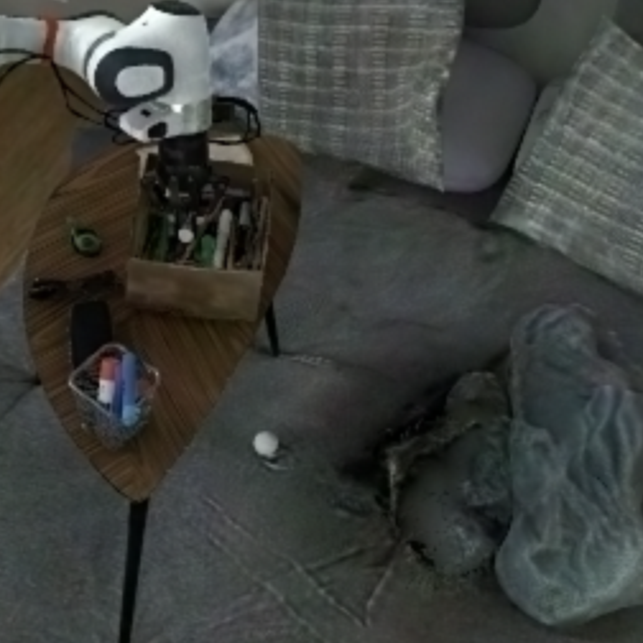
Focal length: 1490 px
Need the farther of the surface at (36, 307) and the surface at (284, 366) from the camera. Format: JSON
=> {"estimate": "surface at (284, 366)"}
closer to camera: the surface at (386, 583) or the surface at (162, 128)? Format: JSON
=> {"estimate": "surface at (162, 128)"}
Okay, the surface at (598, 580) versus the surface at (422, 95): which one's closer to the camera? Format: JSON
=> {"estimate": "surface at (598, 580)"}
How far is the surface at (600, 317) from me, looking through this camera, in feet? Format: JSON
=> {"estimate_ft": 9.5}
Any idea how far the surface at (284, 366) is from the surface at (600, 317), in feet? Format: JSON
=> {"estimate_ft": 2.0}
